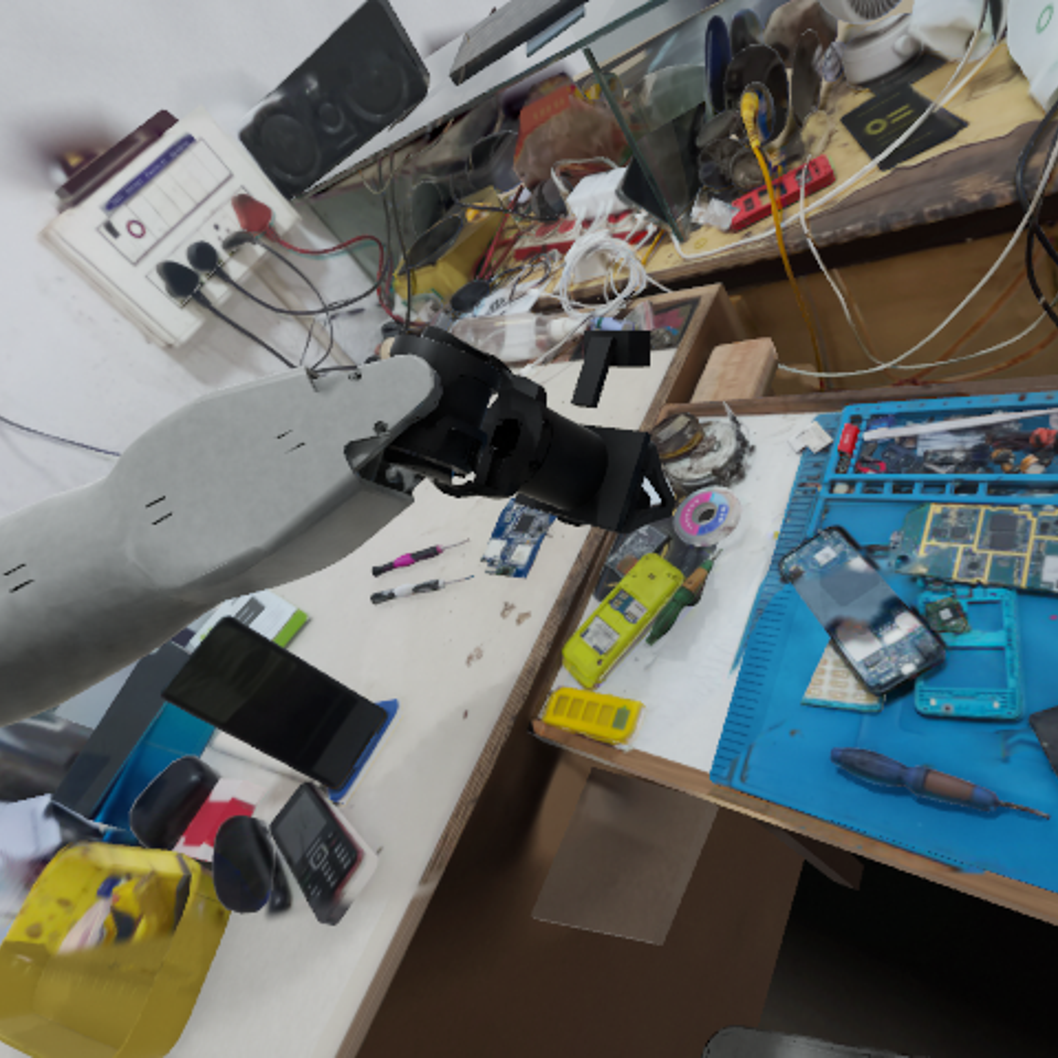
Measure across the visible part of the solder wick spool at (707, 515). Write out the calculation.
Real span ≈ 5.8 cm
Endpoints: (683, 540), (732, 491)
Span in the image = sqrt((732 - 683)^2 + (540 - 491)^2) = 69 px
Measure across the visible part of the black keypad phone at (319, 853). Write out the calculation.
Real span ≈ 6.2 cm
Endpoints: (293, 875), (352, 826)
Span in the image = sqrt((352 - 293)^2 + (875 - 826)^2) = 77 px
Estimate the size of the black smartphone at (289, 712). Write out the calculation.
Real span ≈ 16.4 cm
Endpoints: (191, 654), (361, 755)
Span in the image = sqrt((361 - 191)^2 + (755 - 654)^2) = 198 px
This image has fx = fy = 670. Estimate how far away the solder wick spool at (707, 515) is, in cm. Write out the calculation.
Depth = focal length * real span / span in the image = 670 * 5.8 / 69 = 56.3 cm
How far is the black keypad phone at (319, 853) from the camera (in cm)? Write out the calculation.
Depth = focal length * real span / span in the image = 670 * 6.2 / 77 = 53.9 cm
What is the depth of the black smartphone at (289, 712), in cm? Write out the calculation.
Depth = focal length * real span / span in the image = 670 * 16.4 / 198 = 55.5 cm
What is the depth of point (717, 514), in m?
0.55
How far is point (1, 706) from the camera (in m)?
0.35
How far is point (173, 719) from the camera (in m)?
0.75
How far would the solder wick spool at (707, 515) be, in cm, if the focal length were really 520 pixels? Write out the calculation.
Depth = focal length * real span / span in the image = 520 * 5.8 / 69 = 43.7 cm
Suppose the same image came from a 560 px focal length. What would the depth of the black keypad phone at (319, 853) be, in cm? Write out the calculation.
Depth = focal length * real span / span in the image = 560 * 6.2 / 77 = 45.1 cm
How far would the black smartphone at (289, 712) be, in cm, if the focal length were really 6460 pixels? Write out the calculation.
Depth = focal length * real span / span in the image = 6460 * 16.4 / 198 = 535.1 cm
